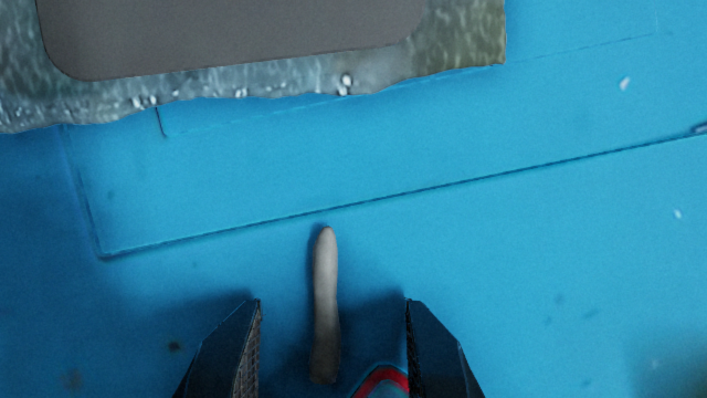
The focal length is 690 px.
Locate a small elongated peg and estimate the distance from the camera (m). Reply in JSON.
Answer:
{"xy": [330, 355], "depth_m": 0.142}

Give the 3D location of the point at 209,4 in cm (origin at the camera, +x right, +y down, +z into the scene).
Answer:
(-2.6, -3.5, 12.4)

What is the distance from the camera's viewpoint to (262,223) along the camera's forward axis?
5.64 inches

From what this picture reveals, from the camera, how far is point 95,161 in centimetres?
14.2

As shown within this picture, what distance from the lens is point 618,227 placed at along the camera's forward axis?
14.3cm

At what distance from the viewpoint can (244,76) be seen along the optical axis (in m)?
0.129

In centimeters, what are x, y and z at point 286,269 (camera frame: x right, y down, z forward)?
(-1.4, 1.5, 14.5)

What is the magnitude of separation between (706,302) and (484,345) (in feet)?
0.155

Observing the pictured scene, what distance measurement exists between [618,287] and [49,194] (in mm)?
120

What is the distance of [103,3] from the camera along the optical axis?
0.408 ft

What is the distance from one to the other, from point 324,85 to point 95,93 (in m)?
0.043

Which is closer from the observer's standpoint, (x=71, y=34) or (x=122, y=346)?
(x=71, y=34)

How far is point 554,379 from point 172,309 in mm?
83

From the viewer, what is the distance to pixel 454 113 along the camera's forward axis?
14.0 centimetres

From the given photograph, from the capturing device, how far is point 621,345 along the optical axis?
0.483ft

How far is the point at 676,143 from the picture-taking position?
0.140 meters
